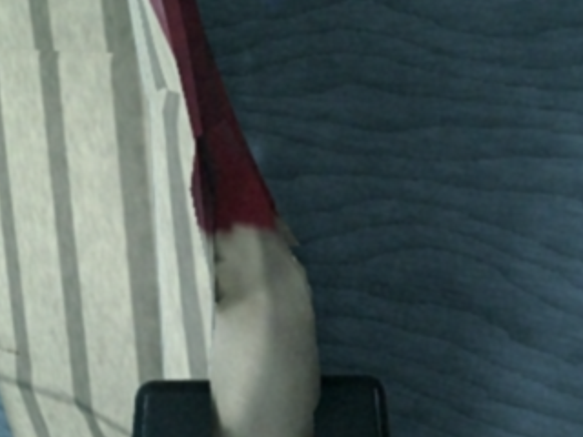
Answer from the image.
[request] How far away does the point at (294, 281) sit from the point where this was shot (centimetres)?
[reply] 11.3 cm
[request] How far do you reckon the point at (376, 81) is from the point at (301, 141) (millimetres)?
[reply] 19 mm
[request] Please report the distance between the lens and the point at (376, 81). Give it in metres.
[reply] 0.169 m
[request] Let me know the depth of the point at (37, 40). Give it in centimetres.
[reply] 20.5 cm
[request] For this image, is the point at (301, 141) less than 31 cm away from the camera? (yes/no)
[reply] yes
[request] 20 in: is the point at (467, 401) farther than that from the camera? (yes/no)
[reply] no
